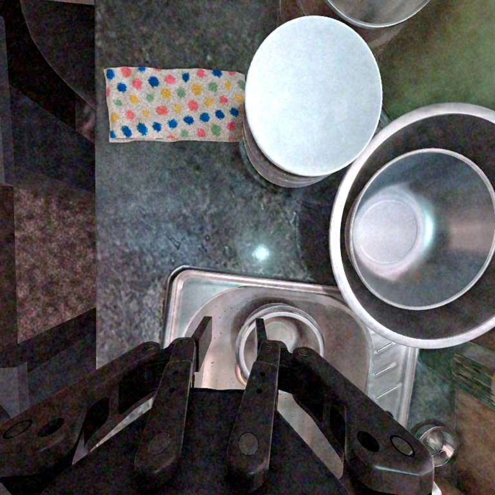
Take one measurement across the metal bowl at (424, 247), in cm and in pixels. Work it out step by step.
Real span ≈ 20.7 cm
Edges: (419, 149), (419, 310)
Apparent span = 310 - 149 = 161 px
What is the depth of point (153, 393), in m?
0.098
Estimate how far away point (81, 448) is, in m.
0.064
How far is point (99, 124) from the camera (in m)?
0.258
